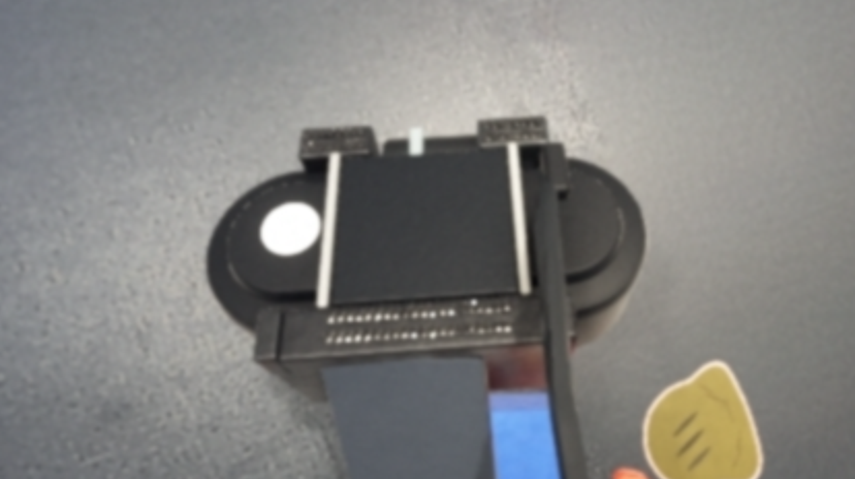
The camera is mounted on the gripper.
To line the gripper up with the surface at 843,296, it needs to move 145 mm right.
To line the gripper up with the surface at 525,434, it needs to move 7 mm right.
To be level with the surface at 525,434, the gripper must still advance 10 mm.
